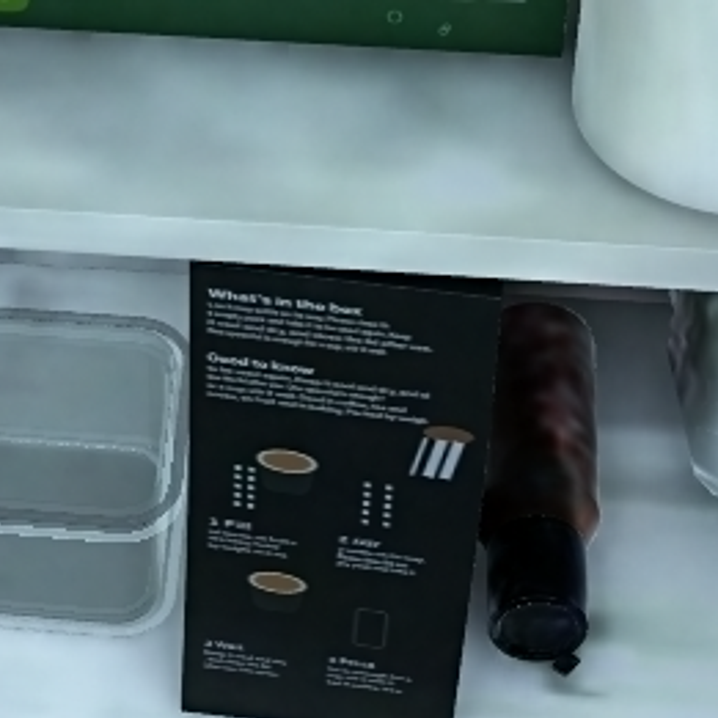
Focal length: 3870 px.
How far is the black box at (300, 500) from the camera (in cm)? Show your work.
Real size ≈ 10.9 cm
Edges: (187, 493), (481, 512)
Size in pixels = sqrt((481 - 187)^2 + (512 - 493)^2) = 295 px
Distance from the camera = focal length * real size / size in pixels = 3870 * 10.9 / 295 = 143.0 cm
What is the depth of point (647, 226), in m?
1.326
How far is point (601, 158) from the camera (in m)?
1.347
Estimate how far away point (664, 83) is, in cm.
129.8
